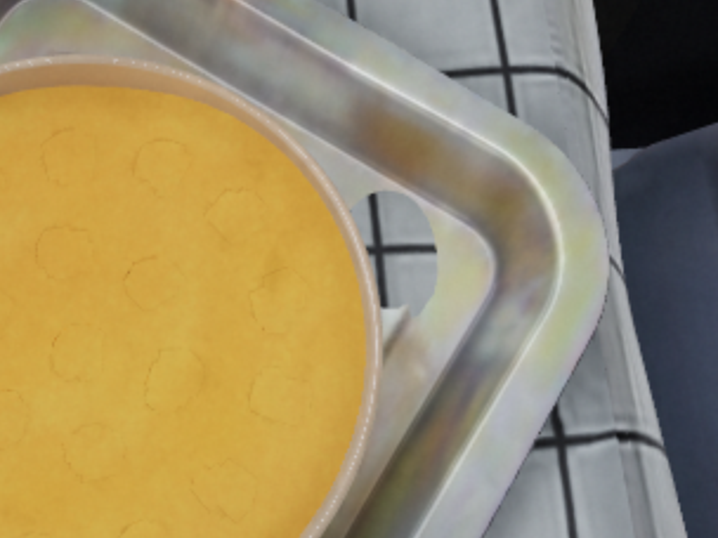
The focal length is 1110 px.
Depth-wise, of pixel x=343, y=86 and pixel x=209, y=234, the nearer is pixel x=209, y=234.
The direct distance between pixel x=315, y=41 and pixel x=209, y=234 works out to 6.9cm.
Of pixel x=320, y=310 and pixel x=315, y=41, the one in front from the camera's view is pixel x=320, y=310.
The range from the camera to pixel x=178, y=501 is 20.3cm.
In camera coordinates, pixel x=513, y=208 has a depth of 26.1cm.
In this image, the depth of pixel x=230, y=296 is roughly 21.3cm.
